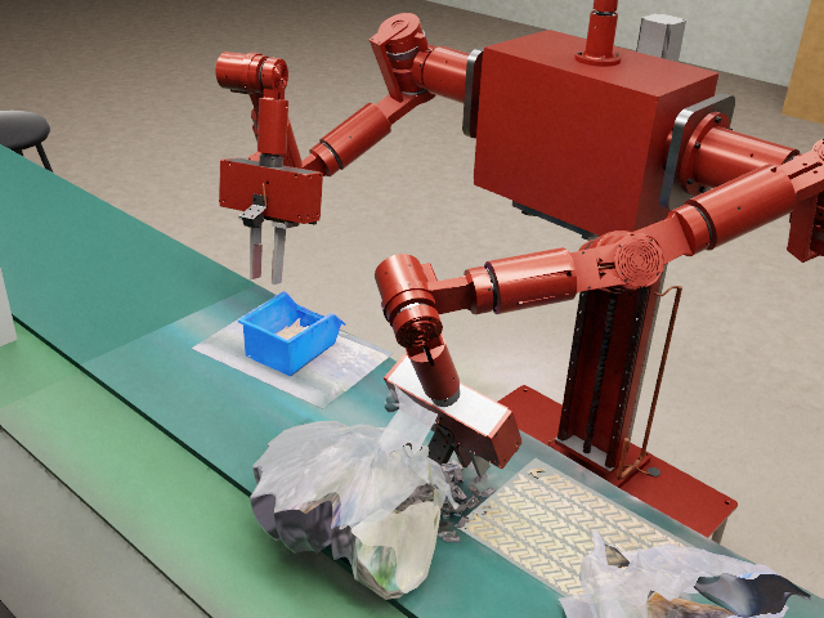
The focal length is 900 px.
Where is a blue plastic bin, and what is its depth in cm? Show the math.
Pixel: (277, 353)
Edge pixels: (246, 315), (324, 351)
Apparent size = √((324 − 246)² + (351 − 315)²) = 86 px
True size ≈ 13.6 cm
Distance from the camera = focal length × true size ÷ apparent size = 900 × 13.6 ÷ 86 = 142.3 cm
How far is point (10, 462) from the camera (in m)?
1.22
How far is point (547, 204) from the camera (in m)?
1.38
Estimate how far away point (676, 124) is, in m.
1.19
